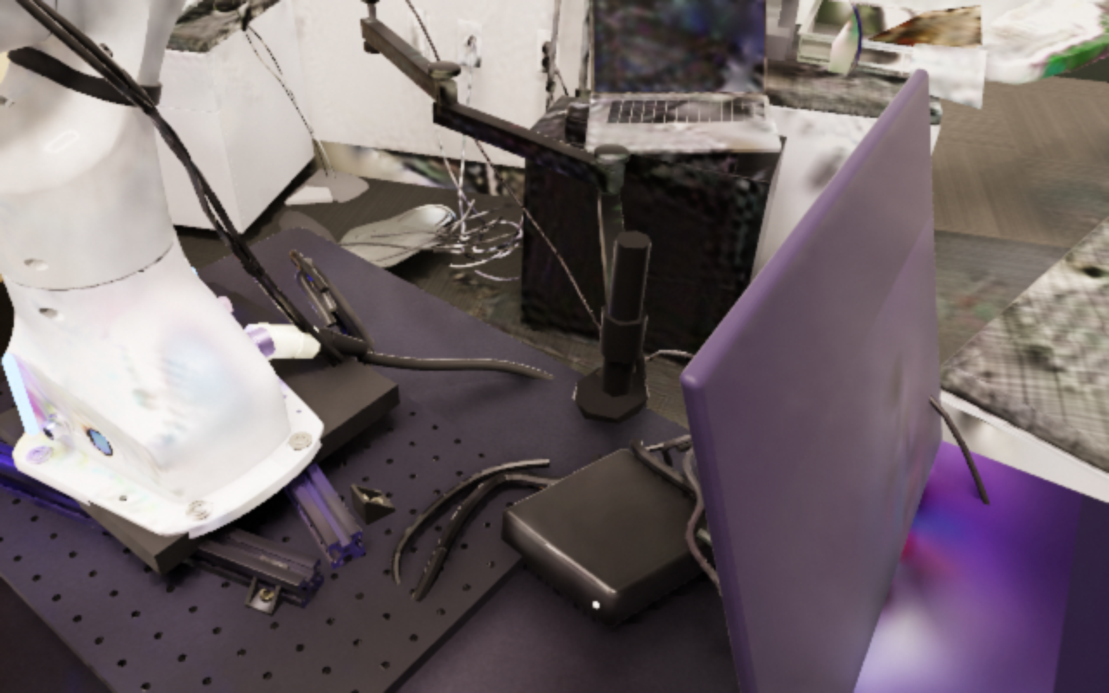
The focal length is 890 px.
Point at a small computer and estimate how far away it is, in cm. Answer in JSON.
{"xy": [628, 517], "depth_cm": 63.0}
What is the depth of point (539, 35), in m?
2.389
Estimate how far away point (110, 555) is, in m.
0.615
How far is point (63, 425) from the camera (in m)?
0.604
